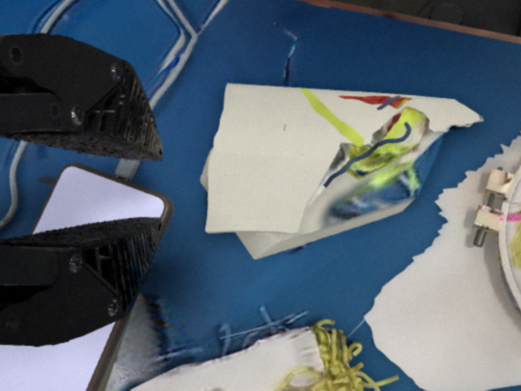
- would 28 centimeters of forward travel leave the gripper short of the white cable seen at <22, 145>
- Nope.
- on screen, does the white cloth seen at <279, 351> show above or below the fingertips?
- Below.
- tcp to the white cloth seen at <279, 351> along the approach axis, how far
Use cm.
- 6.7 centimeters.
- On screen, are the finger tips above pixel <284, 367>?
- Yep.
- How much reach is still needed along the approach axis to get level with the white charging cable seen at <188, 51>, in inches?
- 4.3 inches.
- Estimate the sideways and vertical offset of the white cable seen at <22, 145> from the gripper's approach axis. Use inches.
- Left: 5.7 inches, then up: 1.2 inches.
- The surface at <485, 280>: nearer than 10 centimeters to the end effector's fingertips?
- Nope.
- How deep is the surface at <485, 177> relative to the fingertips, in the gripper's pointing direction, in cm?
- 11.3 centimeters.
